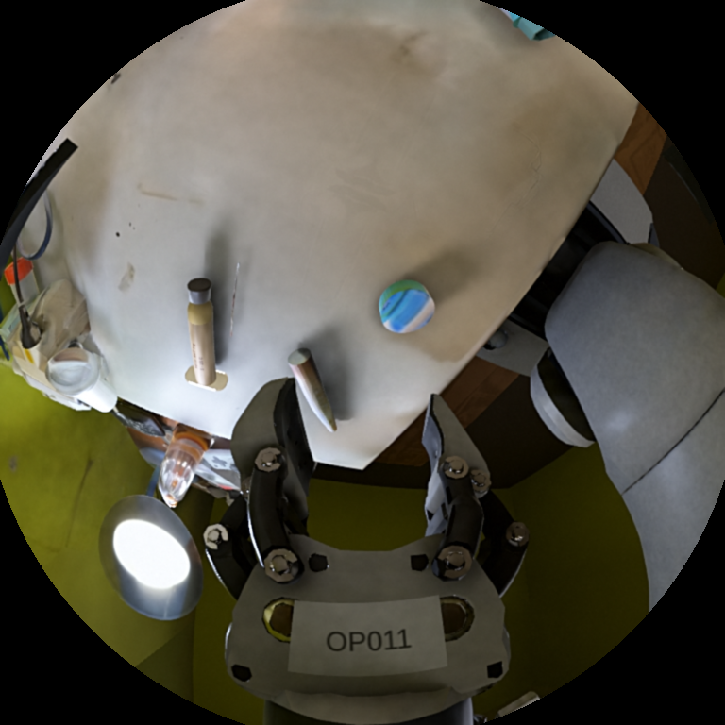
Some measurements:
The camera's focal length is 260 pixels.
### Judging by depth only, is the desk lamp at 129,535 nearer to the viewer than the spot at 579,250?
Yes.

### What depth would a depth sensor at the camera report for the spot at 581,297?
0.183 meters.

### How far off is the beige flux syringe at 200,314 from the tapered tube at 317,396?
0.105 meters.

